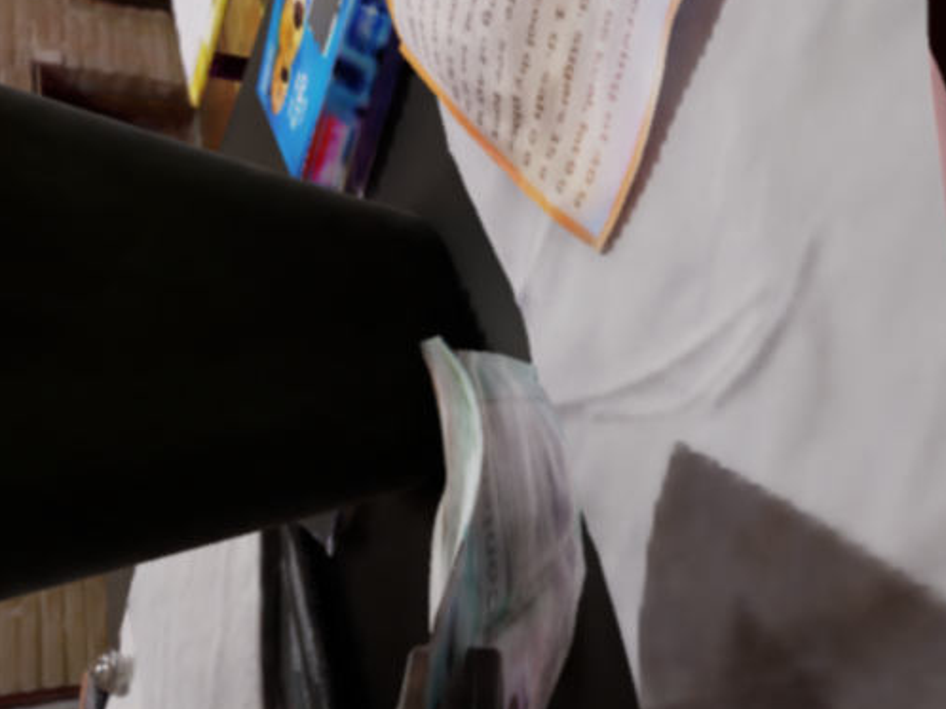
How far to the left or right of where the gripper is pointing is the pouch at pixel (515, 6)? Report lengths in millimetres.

right: 11

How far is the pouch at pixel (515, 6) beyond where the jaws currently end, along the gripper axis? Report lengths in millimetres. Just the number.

256

